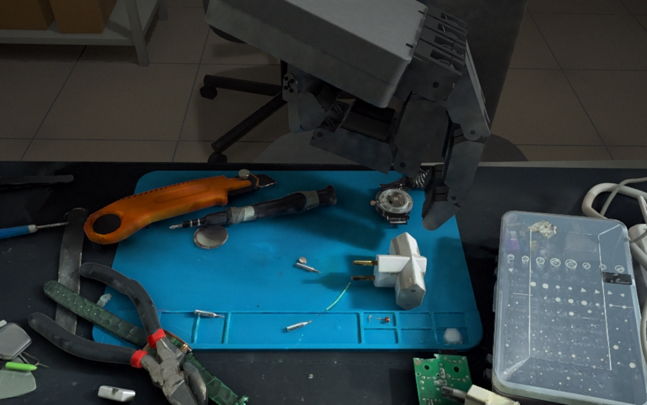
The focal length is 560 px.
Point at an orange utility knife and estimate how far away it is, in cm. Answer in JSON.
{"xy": [193, 195], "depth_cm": 49.7}
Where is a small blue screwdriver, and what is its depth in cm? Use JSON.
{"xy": [6, 232], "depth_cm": 47.5}
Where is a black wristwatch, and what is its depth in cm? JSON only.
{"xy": [406, 183], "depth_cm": 53.2}
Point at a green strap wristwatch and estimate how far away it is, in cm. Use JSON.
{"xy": [108, 317], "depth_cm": 41.7}
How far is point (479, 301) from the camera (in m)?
0.445
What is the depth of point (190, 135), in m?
1.764
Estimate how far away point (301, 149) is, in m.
1.067
